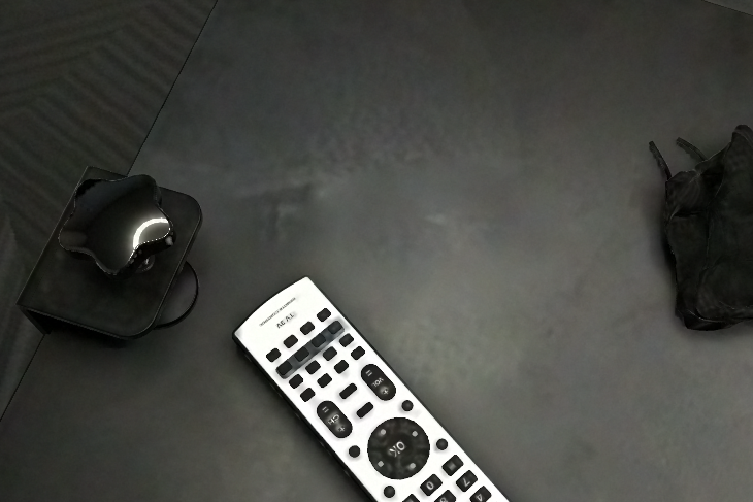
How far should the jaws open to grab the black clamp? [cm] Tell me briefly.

The true width of the black clamp is 7.8 cm.

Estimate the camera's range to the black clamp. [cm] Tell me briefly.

Measured from the camera, the black clamp is 47.7 cm away.

